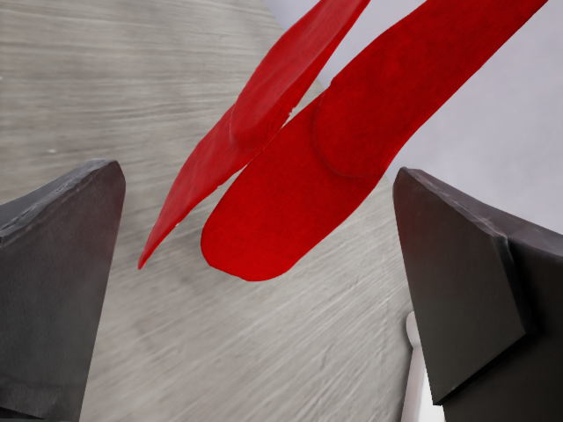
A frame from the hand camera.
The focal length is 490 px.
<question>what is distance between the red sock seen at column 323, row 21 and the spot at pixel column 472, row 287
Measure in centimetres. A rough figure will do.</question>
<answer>14cm.</answer>
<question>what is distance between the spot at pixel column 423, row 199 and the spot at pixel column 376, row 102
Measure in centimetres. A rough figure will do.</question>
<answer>14cm.</answer>
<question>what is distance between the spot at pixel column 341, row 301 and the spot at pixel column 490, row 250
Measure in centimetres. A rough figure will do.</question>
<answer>36cm.</answer>
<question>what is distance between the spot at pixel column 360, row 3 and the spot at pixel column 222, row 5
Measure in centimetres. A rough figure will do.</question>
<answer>49cm.</answer>
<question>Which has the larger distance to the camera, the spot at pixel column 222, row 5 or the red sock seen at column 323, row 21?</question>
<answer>The spot at pixel column 222, row 5.</answer>
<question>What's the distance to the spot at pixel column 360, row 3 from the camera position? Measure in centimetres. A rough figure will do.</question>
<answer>17cm.</answer>
